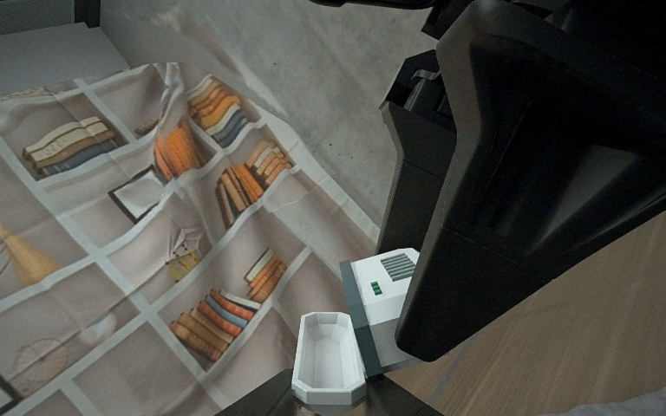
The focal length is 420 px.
Please compare pixel (628, 315) and pixel (528, 348) and say which is nearer to the camera.
pixel (628, 315)
Estimate the distance between the camera and pixel (618, 110). Measure in centimeters.
7.5
What is the distance between pixel (618, 110) and pixel (628, 306), measured point to point, in centimeters?
55.4
For the log: distance between pixel (528, 348) and pixel (662, 298), in centimeters?
17.1
More than 3.5 cm between the camera and pixel (660, 148)? Write 1 for yes and 0 for no.
1
Compared with pixel (662, 298), is pixel (474, 322) farther from the camera? Write 1 for yes and 0 for no.
0
Pixel (628, 306) — depth, in centimeters?
51.4
